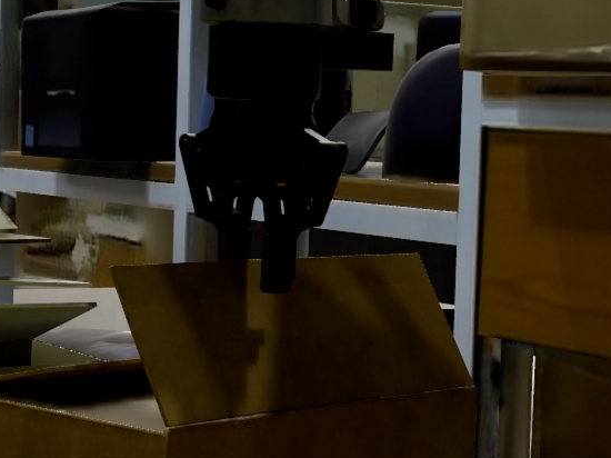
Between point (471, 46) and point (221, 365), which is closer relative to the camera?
point (221, 365)

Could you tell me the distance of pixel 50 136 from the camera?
1877mm

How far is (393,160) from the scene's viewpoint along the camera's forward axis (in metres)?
1.465

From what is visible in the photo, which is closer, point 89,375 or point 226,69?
point 226,69

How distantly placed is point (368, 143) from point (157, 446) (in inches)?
19.42

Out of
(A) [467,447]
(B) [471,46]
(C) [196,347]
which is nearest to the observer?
(C) [196,347]

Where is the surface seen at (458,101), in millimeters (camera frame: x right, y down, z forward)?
(119, -99, 1422)

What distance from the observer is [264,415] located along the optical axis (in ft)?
3.808

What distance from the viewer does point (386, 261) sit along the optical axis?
132.7 cm

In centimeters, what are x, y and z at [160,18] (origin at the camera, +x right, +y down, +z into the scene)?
(-14.3, -20.8, 179.9)

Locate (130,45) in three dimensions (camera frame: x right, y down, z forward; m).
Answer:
(-0.171, -0.180, 1.783)

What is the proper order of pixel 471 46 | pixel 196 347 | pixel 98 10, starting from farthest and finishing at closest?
pixel 98 10, pixel 471 46, pixel 196 347

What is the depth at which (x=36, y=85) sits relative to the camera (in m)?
1.911

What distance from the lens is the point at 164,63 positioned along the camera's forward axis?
1.804m

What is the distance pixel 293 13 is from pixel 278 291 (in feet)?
0.595

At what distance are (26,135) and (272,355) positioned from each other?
81.2cm

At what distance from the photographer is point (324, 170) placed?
45.69 inches

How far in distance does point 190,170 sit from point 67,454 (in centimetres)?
21.0

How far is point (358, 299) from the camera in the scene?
1.283 metres

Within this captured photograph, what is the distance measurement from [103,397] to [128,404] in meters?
0.029

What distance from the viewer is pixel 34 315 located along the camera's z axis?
154.1 centimetres

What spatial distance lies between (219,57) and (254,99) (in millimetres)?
37

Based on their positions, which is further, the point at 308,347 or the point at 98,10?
the point at 98,10
